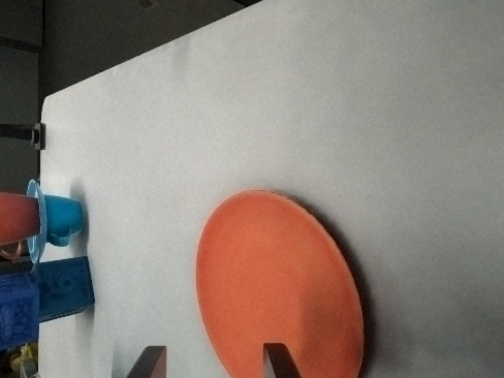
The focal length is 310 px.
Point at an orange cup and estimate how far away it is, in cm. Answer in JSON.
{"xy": [14, 221], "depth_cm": 32.2}
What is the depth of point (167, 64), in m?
0.219
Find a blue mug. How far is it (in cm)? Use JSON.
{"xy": [61, 212], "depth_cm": 35.3}
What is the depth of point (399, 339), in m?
0.105
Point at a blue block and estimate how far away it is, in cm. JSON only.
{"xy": [17, 305], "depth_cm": 29.7}
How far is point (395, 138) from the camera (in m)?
0.105
